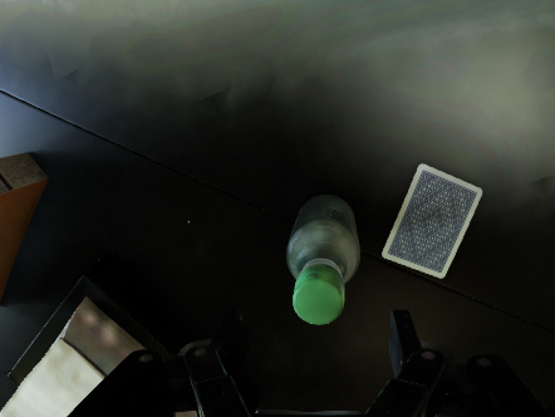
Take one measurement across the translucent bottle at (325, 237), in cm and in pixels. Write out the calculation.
Actual size ~ 4.3 cm
Edges: (290, 234), (359, 241)
Apparent size = sqrt((359 - 290)**2 + (241 - 234)**2) = 69 px
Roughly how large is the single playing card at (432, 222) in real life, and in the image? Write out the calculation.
Actual size ~ 8.9 cm
Edges: (413, 268), (452, 175)
Apparent size = sqrt((452 - 413)**2 + (268 - 175)**2) = 101 px
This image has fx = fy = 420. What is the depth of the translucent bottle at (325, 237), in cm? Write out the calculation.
Distance from the camera = focal length * actual size / apparent size = 420 * 4.3 / 69 = 26.2 cm
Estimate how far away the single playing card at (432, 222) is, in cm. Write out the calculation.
Distance from the camera = focal length * actual size / apparent size = 420 * 8.9 / 101 = 37.0 cm
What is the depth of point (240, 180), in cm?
35.1
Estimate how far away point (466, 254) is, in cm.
36.7
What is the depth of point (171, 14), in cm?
31.6
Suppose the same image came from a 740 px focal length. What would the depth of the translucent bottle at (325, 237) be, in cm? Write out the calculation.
Distance from the camera = focal length * actual size / apparent size = 740 * 4.3 / 69 = 46.1 cm
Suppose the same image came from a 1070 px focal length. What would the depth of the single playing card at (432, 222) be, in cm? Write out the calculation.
Distance from the camera = focal length * actual size / apparent size = 1070 * 8.9 / 101 = 94.3 cm
